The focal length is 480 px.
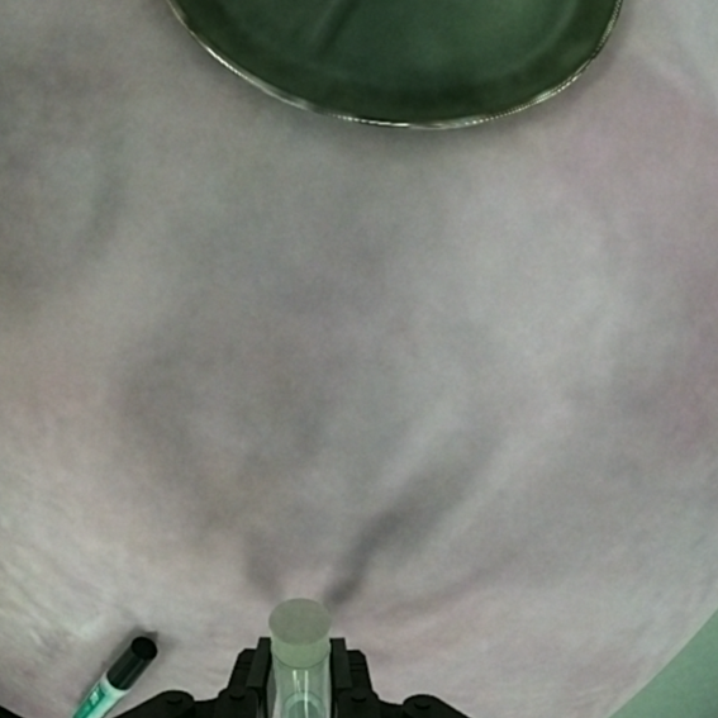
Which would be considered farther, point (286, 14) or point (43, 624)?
point (43, 624)

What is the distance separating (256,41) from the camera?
4.24 inches

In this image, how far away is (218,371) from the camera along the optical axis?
143 millimetres

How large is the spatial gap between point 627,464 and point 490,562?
0.07 m

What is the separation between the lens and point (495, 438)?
6.11 inches

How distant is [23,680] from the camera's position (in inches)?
8.42

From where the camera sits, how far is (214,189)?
0.12 m

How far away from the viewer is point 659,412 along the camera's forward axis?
15.6 cm

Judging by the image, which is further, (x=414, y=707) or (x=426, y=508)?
(x=426, y=508)

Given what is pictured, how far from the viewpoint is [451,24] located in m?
0.11

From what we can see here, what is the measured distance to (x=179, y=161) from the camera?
0.12m

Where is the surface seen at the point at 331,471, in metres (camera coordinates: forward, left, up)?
(0.157, 0.009, -0.038)

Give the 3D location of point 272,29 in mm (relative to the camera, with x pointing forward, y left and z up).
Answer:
(108, 22, 91)

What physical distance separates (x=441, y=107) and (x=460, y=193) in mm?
26

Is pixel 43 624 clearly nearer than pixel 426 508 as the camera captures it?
No

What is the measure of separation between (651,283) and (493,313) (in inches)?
2.35

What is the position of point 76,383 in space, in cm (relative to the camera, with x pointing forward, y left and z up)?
(14.3, 9.6, -0.9)

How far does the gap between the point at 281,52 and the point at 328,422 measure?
11.2 centimetres

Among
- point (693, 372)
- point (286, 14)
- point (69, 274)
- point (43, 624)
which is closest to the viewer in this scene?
point (286, 14)

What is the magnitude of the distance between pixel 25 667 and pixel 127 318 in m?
0.27

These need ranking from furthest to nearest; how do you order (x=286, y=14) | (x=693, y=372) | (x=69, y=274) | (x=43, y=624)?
(x=43, y=624)
(x=693, y=372)
(x=69, y=274)
(x=286, y=14)

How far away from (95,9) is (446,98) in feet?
0.37

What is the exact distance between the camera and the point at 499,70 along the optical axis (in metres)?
0.11
